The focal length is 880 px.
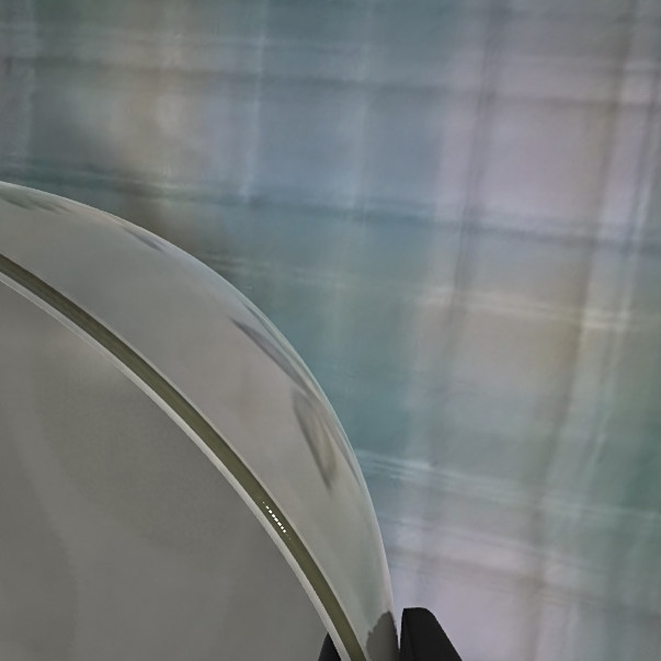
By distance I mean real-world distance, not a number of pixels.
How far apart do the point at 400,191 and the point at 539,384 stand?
0.216 ft

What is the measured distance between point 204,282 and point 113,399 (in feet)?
0.200

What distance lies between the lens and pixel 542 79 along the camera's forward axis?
229mm

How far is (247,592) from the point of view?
0.155 metres

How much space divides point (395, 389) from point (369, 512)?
152 mm

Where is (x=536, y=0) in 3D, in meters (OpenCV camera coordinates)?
(0.053, -0.085, 0.226)

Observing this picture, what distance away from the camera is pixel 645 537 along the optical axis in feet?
0.796

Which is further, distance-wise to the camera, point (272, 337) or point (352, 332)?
point (352, 332)

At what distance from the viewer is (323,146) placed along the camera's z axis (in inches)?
9.79

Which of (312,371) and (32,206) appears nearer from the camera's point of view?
(32,206)

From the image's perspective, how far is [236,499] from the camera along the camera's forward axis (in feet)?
0.502

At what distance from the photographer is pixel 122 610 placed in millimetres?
166

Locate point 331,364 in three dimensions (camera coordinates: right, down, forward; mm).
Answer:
(0, 10, 259)

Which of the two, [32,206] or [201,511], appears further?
[201,511]

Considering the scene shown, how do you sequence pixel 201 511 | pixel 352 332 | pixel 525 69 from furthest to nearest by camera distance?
pixel 352 332 > pixel 525 69 > pixel 201 511

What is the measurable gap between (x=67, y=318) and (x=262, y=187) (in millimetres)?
189

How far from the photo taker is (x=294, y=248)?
0.841 ft

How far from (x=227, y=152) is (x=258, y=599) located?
144mm

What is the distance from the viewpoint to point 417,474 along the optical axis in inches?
10.15

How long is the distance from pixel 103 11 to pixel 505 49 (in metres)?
0.119

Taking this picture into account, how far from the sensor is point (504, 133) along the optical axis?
23.4 cm

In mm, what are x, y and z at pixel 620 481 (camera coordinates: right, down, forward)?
(79, 41, 242)

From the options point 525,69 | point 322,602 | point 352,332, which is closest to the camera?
point 322,602
